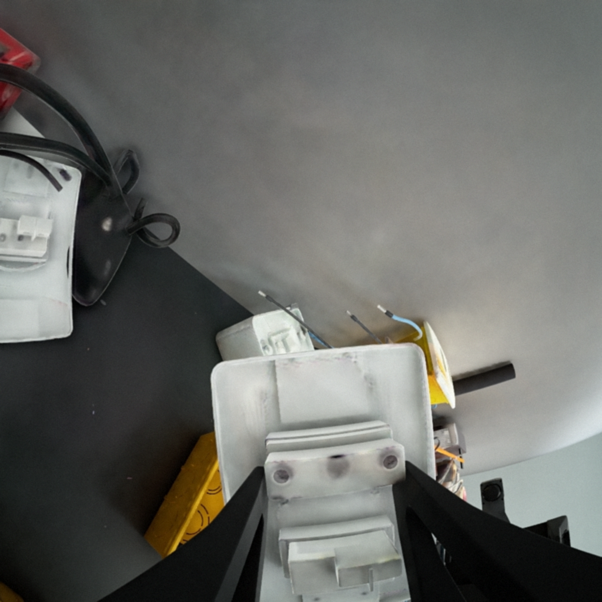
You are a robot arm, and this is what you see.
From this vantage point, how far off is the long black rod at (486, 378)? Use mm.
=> about 418 mm
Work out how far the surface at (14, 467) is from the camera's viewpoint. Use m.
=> about 0.09 m
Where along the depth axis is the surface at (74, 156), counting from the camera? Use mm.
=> about 127 mm
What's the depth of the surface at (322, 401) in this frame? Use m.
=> about 0.11 m
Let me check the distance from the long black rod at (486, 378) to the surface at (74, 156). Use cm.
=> about 58 cm
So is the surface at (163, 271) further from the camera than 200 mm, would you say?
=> yep
